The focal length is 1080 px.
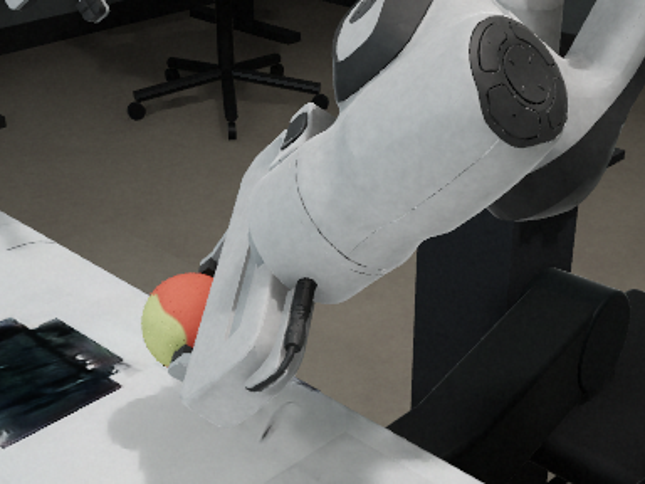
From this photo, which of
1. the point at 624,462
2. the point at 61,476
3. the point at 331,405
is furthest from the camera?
the point at 624,462

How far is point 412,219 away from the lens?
55.3 centimetres

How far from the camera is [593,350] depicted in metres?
1.264

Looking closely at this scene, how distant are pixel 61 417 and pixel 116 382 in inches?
2.11

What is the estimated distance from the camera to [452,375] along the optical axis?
3.808ft

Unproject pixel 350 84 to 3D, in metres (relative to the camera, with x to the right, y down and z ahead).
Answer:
(0.015, -0.086, 0.588)

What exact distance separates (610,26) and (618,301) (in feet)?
2.263

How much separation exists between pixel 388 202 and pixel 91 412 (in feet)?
1.058

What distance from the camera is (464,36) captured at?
20.55 inches

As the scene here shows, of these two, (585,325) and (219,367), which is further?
(585,325)

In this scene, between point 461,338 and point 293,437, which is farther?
point 461,338

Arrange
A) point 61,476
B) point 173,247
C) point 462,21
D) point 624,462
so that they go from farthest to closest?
point 173,247, point 624,462, point 61,476, point 462,21

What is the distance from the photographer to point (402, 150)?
0.533 m

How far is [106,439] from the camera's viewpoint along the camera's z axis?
73.4 centimetres

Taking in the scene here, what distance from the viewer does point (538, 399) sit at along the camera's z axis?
1174 millimetres

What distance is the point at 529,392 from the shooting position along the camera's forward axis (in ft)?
3.769

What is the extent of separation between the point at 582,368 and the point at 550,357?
0.093 meters

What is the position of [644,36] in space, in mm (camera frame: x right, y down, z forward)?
(190, -121, 634)

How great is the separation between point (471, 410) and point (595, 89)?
1.784ft

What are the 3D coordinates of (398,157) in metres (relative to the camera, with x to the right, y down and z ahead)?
(0.038, -0.042, 0.535)

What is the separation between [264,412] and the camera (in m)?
0.761

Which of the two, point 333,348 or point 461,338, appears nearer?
point 461,338

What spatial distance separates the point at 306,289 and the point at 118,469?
8.16 inches
